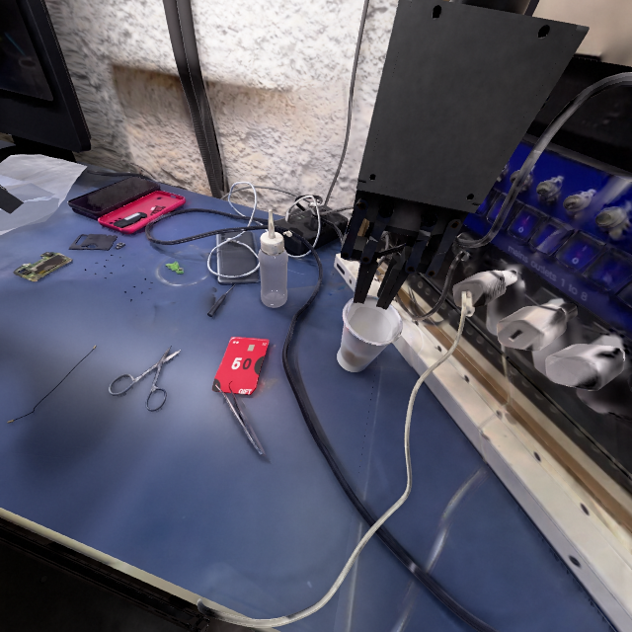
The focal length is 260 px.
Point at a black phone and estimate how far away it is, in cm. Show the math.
Position in the image: (88, 203)
Edge pixels: (79, 210), (154, 182)
Span in the image = √((154 − 79)² + (210 − 182)²) = 80 px
True span ≈ 16.7 cm
Distance = focal length × true span ÷ span in the image = 260 × 16.7 ÷ 80 = 54.3 cm
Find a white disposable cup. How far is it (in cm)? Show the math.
Position in the image: (362, 347)
Edge pixels: (342, 331), (398, 338)
Span in the image = √((398 − 342)² + (338 − 331)²) = 56 px
True span ≈ 6.6 cm
Distance = focal length × true span ÷ span in the image = 260 × 6.6 ÷ 56 = 30.6 cm
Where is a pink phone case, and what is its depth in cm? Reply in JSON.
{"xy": [149, 198], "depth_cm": 59.4}
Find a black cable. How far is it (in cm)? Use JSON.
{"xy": [304, 410], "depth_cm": 31.8}
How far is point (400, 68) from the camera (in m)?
0.14
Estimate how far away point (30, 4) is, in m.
0.39
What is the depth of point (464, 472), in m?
0.30
